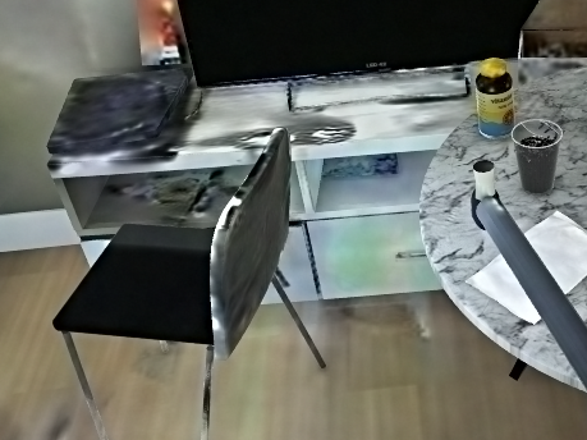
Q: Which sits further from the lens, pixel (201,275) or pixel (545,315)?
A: Pixel (201,275)
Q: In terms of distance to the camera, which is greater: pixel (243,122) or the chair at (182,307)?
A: Pixel (243,122)
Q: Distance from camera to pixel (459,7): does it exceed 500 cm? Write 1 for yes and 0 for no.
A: 0
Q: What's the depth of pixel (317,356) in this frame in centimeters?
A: Around 235 cm
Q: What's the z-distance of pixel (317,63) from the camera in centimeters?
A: Around 227 cm
